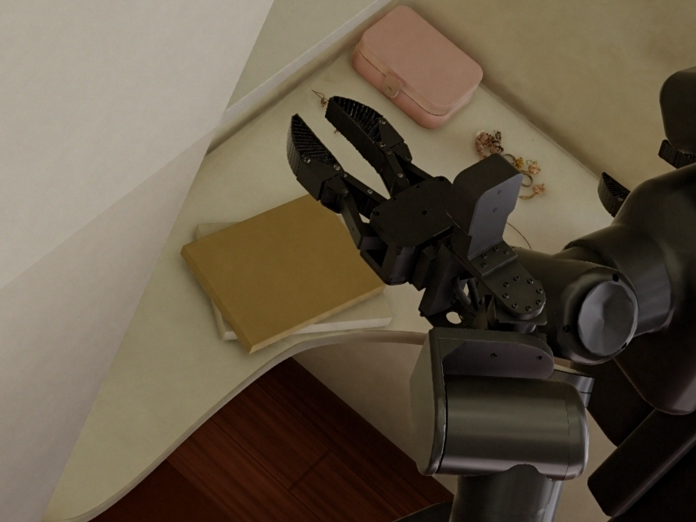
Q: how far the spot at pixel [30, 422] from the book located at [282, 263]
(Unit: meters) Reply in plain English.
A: The spot at pixel [30, 422] and the book located at [282, 263] are 0.63 meters apart.
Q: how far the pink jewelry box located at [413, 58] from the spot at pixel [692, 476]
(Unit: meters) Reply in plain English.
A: The pink jewelry box located at [413, 58] and the spot at pixel [692, 476] are 0.81 meters apart.
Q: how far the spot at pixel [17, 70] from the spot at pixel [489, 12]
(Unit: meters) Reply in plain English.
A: The spot at pixel [17, 70] and the spot at pixel [489, 12] are 1.42 meters apart.
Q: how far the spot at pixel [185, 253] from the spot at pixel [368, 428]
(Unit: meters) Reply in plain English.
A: The spot at pixel [185, 253] and the spot at pixel [368, 428] are 1.05 meters apart.
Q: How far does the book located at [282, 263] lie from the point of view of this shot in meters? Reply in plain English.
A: From the lens, the book located at [282, 263] is about 1.92 meters away.
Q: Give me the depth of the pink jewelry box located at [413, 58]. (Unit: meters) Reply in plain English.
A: In this image, the depth of the pink jewelry box located at [413, 58] is roughly 2.15 meters.
